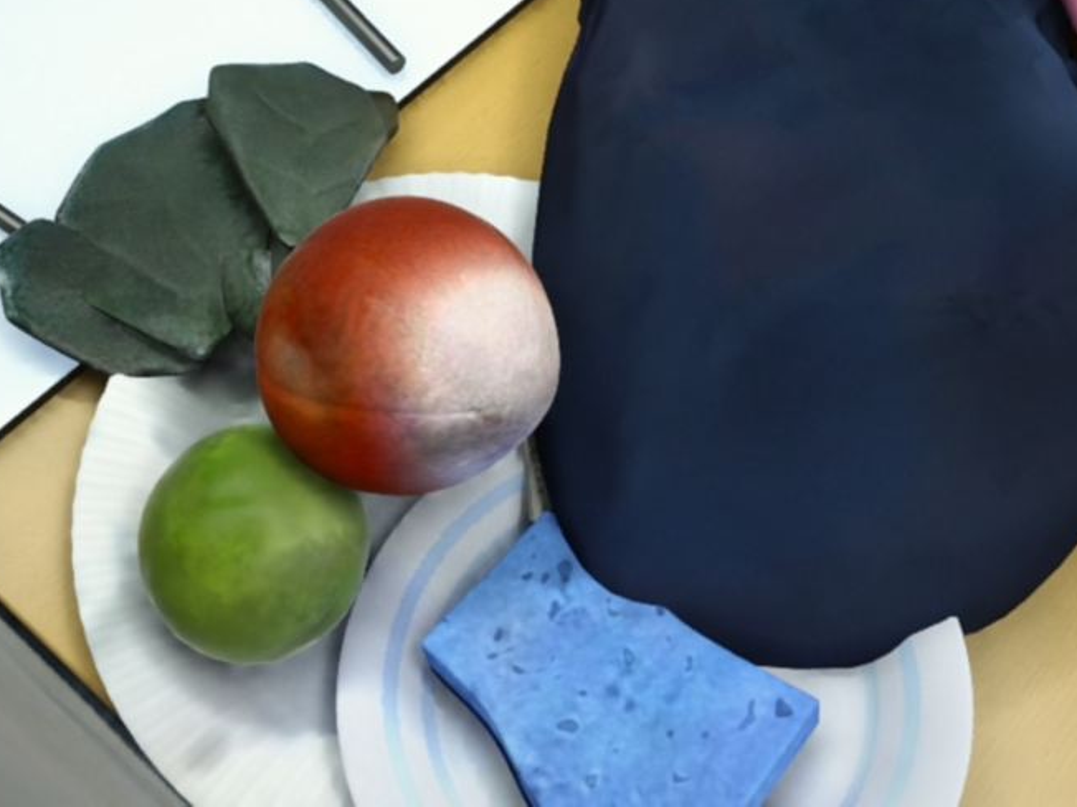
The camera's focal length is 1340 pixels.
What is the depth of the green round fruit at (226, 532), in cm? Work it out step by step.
True size ≈ 6.3 cm
Opposite edges: (157, 480), (341, 620)
Size in pixels = √((341 − 157)² + (620 − 480)²) = 231 px
Depth = focal length × true size ÷ size in pixels = 1340 × 6.3 ÷ 231 = 36.5 cm
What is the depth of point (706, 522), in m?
0.357
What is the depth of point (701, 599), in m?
0.363
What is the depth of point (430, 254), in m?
0.334
